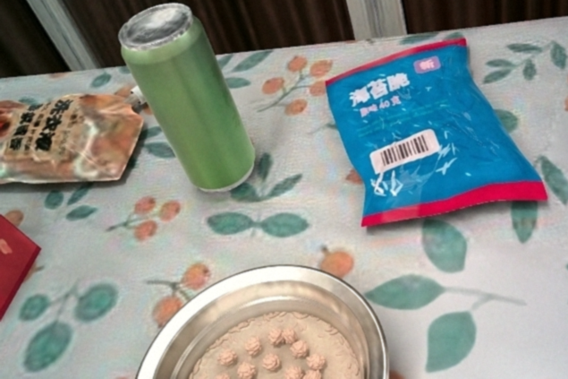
[request] Would a 0.09 m slot accommodate the green can widthwise? Write 1 for yes and 0 for no.
[reply] 1
[request] Measure the width of the blue snack bag from the image. (in m) Answer in a sentence.
[reply] My estimate is 0.110 m.
[request] How long do you think the green can is (m)? Tell me briefly.
[reply] Around 0.140 m long.
[request] Which sits further from the lens, the orange drink pouch located at <74, 133> or the blue snack bag? Answer in a sentence.
[reply] The orange drink pouch is farther.
[request] What's the distance between the green can located at <168, 32> and the blue snack bag located at <397, 130> (m)? Tell me briefly.
[reply] Looks like 0.166 m.
